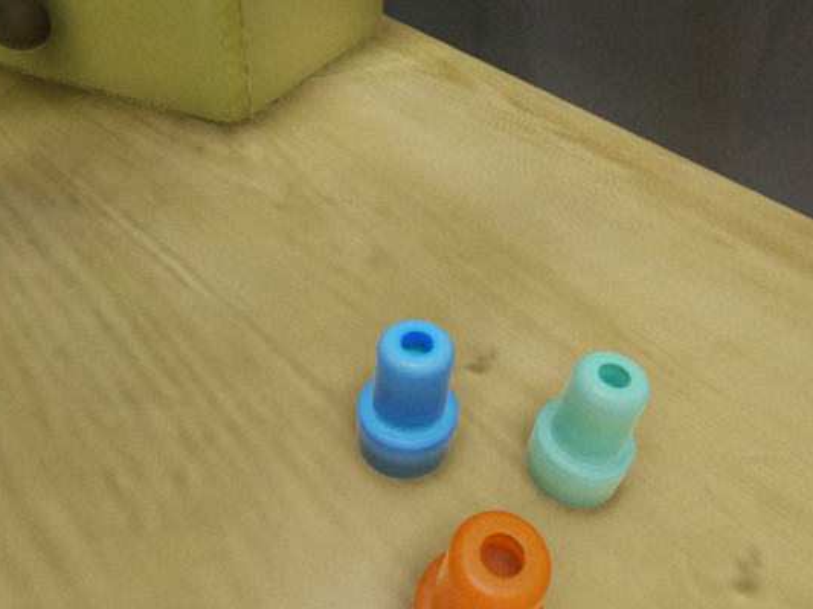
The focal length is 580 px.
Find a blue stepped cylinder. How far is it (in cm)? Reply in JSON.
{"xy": [404, 402], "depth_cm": 13.4}
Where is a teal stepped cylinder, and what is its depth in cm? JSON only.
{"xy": [609, 388], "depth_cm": 13.1}
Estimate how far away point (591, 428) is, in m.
0.134
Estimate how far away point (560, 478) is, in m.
0.144
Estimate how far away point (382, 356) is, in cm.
13.1
